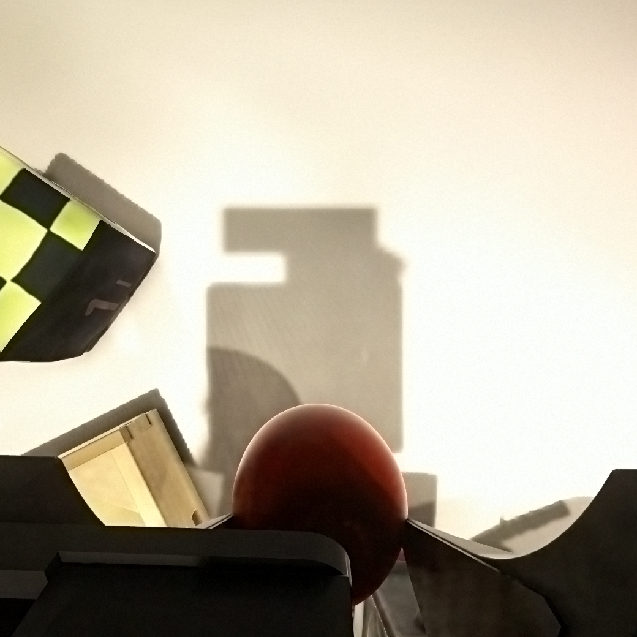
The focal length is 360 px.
Point <116, 514>: more than 90 mm from the lens or not?
(A) Yes
(B) No
-> (A)
What's the depth to point <180, 332>?
(A) 782 mm
(B) 227 mm
(C) 518 mm
(D) 343 mm
-> (B)
depth of point <548, 274>
(A) 260 mm
(B) 2528 mm
(C) 556 mm
(D) 1185 mm
-> (A)
Tell me if point <543, 300> is beyond 120 mm from the camera.
(A) Yes
(B) No
-> (A)
